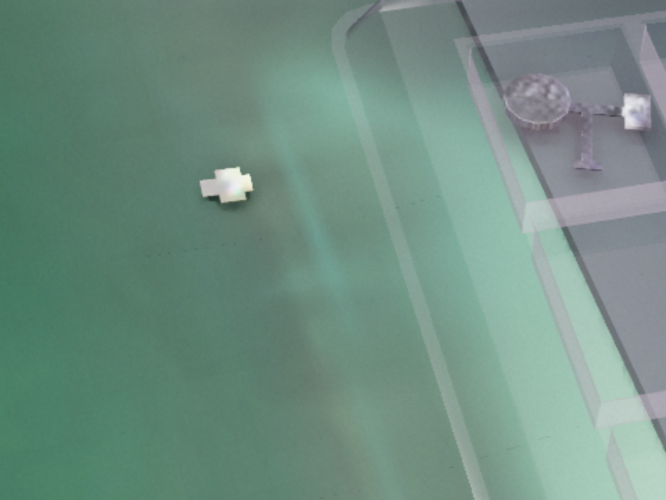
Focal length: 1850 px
What distance is there between the spot at (68,131) and the grey disc at (527,106)?
a) 15.9 centimeters
b) 8.6 centimeters
c) 4.6 centimeters
Answer: b
Need depth of the grey disc at (527,106) from the camera.
a) 58.6 centimeters
b) 34.5 centimeters
c) 20.3 centimeters
d) 99.6 centimeters
Answer: b
How far away from the viewer does the spot at (53,193) sit?
a) 51.4 centimeters
b) 22.2 centimeters
c) 78.3 centimeters
d) 33.7 centimeters
Answer: d
